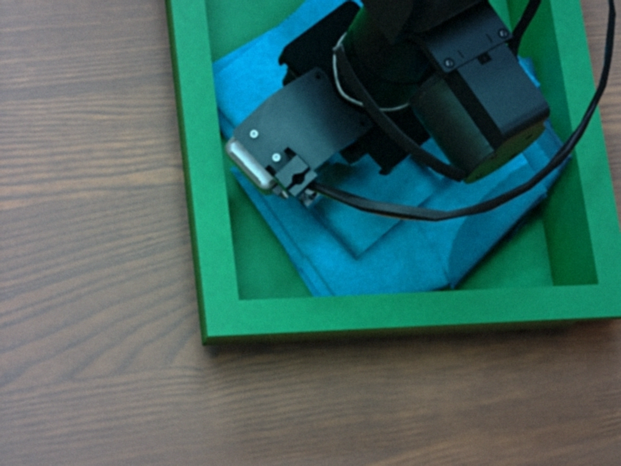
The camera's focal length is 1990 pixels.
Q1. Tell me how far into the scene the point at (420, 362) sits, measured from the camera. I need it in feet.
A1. 4.3 feet

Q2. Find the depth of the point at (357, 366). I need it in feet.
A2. 4.3 feet

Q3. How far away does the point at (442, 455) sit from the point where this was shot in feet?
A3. 4.3 feet

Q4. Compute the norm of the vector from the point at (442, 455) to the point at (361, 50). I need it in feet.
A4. 1.0 feet

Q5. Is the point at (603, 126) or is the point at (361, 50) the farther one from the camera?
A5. The point at (603, 126)

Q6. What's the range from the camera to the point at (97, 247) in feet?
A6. 4.2 feet

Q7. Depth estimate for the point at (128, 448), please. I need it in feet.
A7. 4.1 feet

